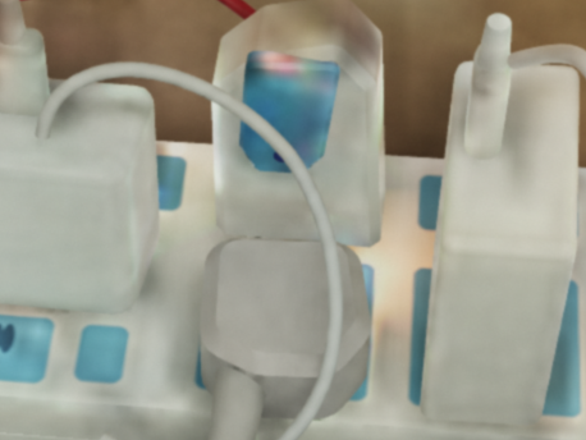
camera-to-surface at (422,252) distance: 0.39 meters
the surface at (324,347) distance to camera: 0.35 meters
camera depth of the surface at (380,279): 0.39 meters
